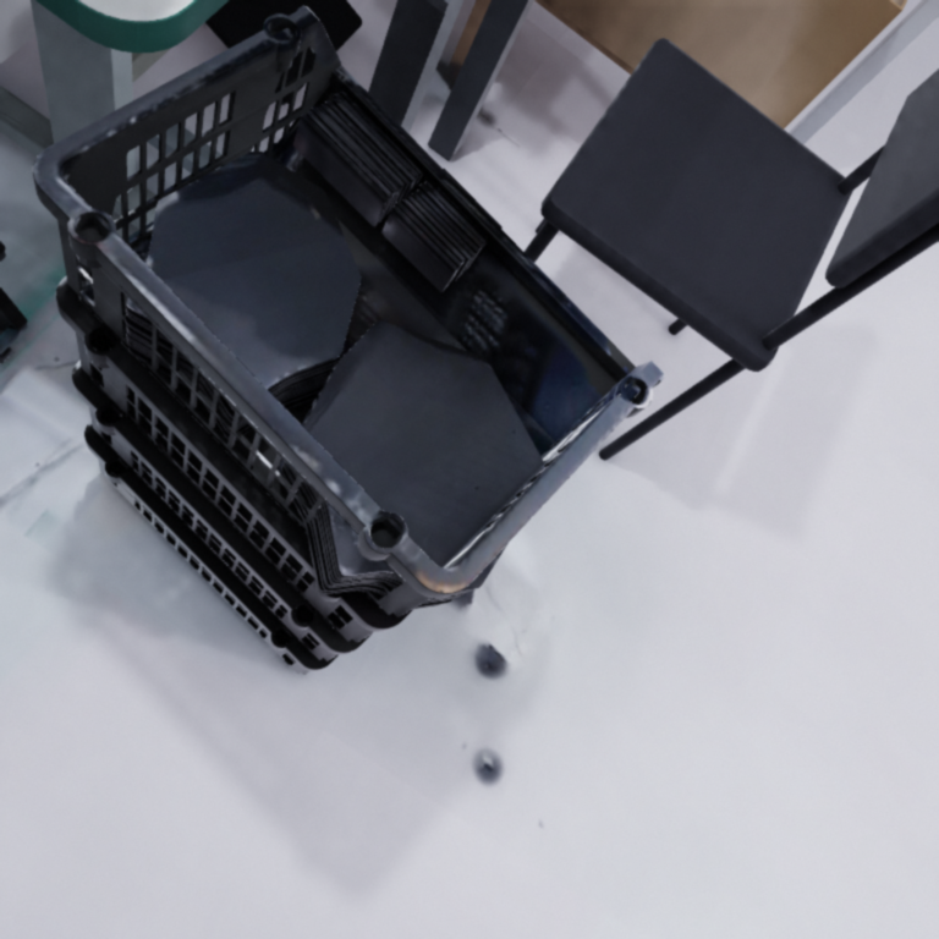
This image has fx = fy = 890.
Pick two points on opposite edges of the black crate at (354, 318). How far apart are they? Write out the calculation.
Physical size ≈ 44.1 cm
Endpoints: (139, 97), (540, 508)
Size in the image = √((540 - 139)² + (508 - 97)²) = 574 px
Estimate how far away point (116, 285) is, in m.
0.713
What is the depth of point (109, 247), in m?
0.640
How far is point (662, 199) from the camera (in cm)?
118.6
